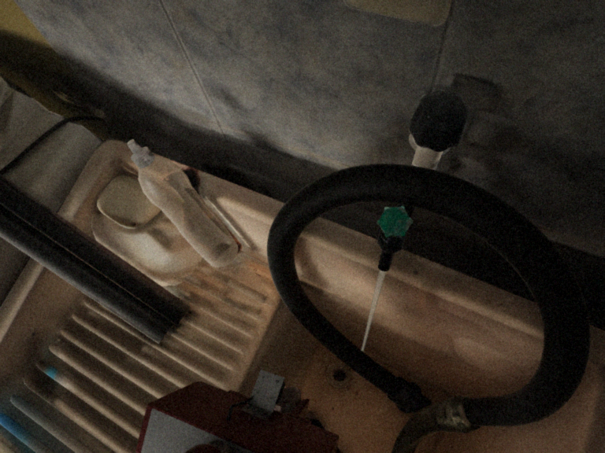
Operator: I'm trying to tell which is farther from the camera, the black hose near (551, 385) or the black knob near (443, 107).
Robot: The black hose.
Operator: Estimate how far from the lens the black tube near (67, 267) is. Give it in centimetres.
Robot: Approximately 53.2 cm.
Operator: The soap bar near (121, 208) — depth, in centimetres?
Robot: Approximately 58.0 cm.
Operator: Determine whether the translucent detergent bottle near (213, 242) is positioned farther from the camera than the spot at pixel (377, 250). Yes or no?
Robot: Yes.
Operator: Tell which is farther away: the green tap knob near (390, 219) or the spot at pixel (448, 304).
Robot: The spot at pixel (448, 304).
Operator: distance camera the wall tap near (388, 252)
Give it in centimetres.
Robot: Approximately 35.5 cm.
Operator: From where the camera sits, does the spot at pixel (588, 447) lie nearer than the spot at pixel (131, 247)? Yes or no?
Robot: Yes.
